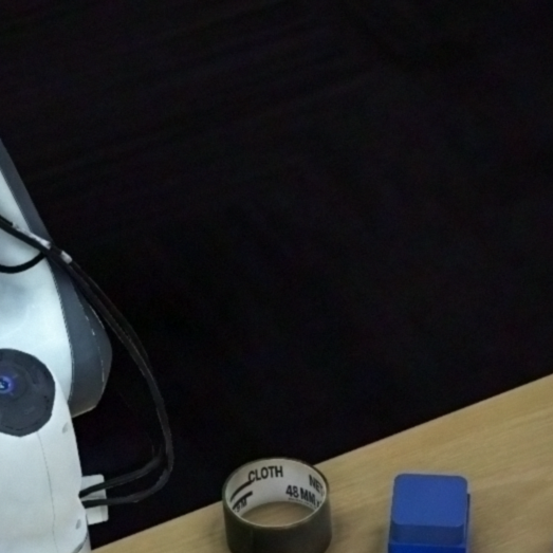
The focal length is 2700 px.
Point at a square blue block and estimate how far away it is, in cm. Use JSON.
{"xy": [416, 548], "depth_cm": 216.8}
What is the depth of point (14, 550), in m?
1.768
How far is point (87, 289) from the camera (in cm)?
183.6
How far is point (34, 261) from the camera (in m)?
1.812
